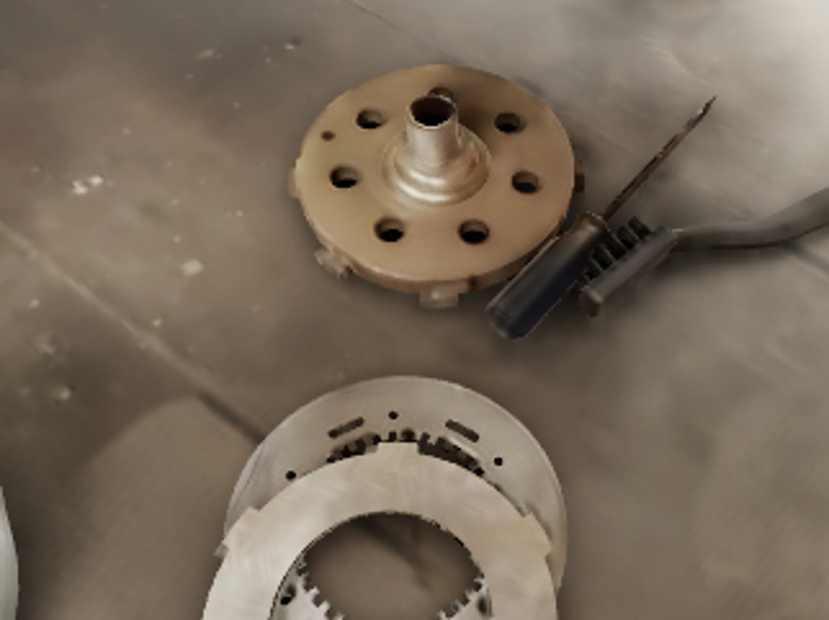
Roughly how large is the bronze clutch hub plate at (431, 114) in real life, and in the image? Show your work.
Actual size ≈ 10.3 cm
Opposite edges: (319, 241), (555, 117)
Size in the image = √((555 - 319)² + (241 - 117)²) = 267 px
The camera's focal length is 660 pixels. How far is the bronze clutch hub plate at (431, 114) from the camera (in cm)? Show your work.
Depth = focal length · actual size / size in the image = 660 · 10.3 / 267 = 25.5 cm
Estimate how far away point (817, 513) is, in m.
0.206
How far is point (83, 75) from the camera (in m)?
0.275
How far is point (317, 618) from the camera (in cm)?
18.6
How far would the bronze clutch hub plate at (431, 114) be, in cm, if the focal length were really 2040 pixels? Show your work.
Depth = focal length · actual size / size in the image = 2040 · 10.3 / 267 = 78.7 cm
